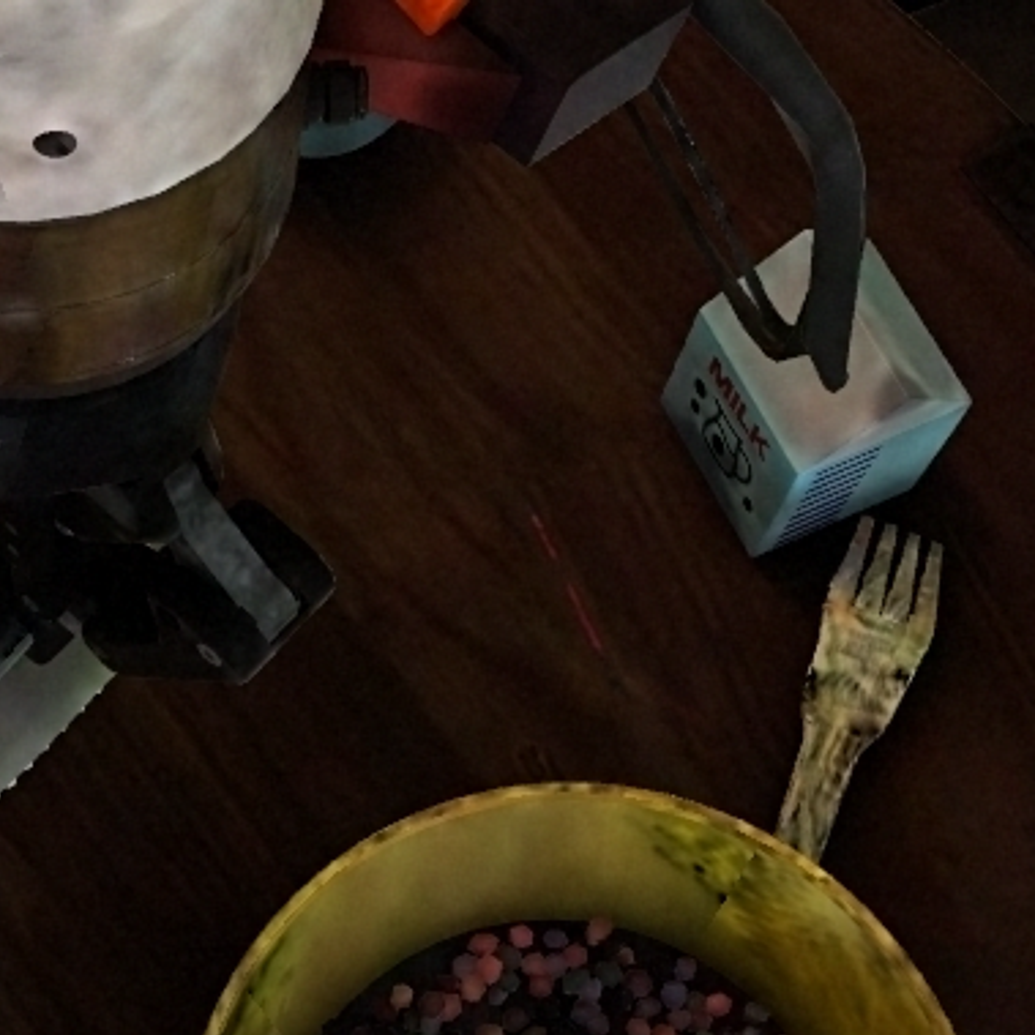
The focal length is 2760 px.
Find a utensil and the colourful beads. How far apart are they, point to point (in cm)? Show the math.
Utensil: pixel (886, 651), depth ≈ 68.7 cm
Colourful beads: pixel (643, 1017), depth ≈ 63.4 cm
Difference across the image ≈ 10.5 cm
Depth difference = 68.7 − 63.4 = 5.3 cm
Straight-line distance = √(difference across the image² + depth difference²) = √(10.5² + 5.3²) = 11.8 cm
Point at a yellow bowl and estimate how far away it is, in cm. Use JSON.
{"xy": [872, 1009], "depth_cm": 61.5}
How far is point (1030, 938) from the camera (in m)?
0.68
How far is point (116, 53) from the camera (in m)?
0.34
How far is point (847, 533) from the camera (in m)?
0.72
